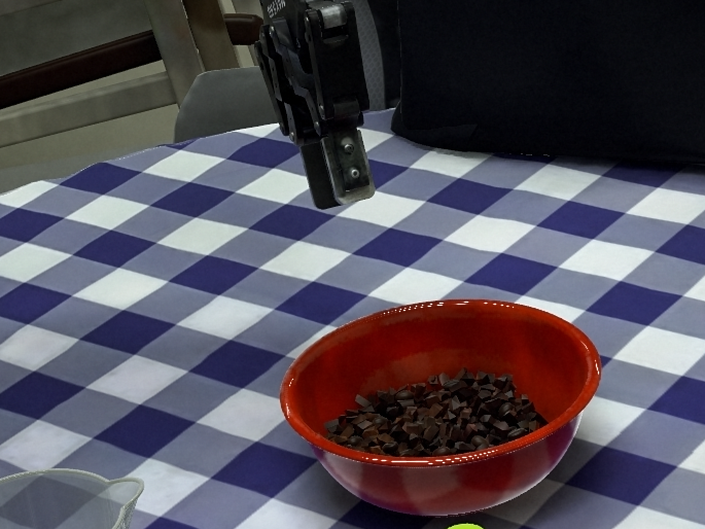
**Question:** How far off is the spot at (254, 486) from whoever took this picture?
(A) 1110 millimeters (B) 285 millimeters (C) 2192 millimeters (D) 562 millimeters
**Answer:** A

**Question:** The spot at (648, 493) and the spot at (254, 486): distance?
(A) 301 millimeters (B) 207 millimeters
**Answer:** B

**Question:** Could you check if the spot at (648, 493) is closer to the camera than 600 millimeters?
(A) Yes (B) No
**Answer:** B

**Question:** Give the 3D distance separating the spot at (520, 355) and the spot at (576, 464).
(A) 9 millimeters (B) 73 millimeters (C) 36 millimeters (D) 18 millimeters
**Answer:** B

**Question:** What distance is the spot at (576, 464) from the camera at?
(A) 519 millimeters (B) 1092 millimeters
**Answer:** B

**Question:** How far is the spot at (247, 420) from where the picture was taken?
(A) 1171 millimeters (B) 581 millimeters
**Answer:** A

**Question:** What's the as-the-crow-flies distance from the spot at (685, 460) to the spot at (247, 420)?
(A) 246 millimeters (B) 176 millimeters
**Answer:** A

